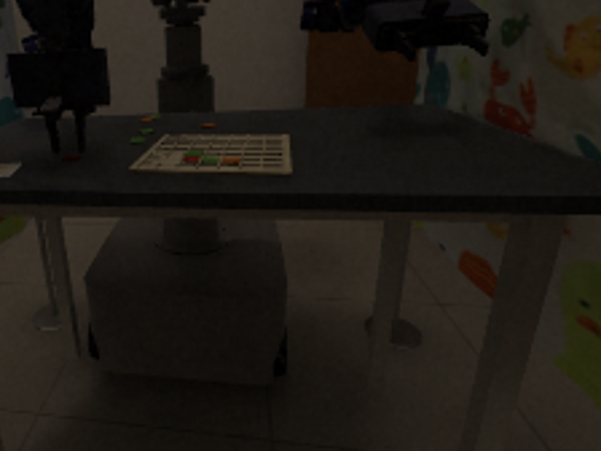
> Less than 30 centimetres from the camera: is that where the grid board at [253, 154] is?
no
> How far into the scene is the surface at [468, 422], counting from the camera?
81.6 centimetres
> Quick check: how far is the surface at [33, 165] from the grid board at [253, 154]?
35.5 centimetres
